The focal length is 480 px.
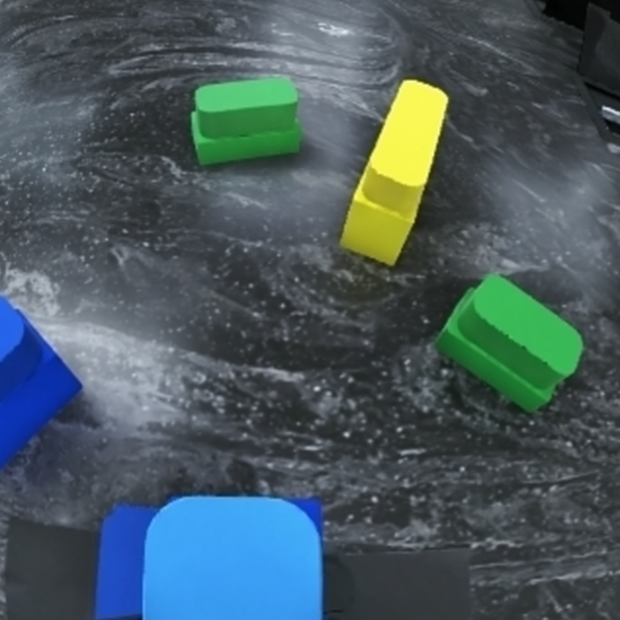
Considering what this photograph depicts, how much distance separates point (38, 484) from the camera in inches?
6.88

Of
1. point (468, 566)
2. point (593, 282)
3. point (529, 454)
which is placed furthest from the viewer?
point (593, 282)

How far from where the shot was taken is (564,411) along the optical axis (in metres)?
0.226

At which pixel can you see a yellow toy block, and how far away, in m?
[376,216], 0.228 m

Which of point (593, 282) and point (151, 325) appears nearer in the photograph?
point (151, 325)

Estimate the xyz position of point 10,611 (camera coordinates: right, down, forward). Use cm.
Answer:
(-12.4, 12.9, 14.5)

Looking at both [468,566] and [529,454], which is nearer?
[468,566]

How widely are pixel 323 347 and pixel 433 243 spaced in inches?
3.72

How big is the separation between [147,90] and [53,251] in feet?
0.488

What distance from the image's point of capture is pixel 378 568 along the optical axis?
179 millimetres

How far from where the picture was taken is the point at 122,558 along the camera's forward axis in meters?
0.119

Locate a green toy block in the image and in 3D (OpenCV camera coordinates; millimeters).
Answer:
[505, 351], at (90, 19, 206)

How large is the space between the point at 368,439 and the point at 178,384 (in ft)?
0.292

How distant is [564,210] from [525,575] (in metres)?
0.240

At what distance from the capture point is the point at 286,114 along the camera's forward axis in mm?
261

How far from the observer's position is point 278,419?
0.206m

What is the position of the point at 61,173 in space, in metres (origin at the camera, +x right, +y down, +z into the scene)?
(-0.154, -0.085, 0.259)

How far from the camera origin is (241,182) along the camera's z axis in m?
0.270

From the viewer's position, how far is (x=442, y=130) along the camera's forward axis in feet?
1.057
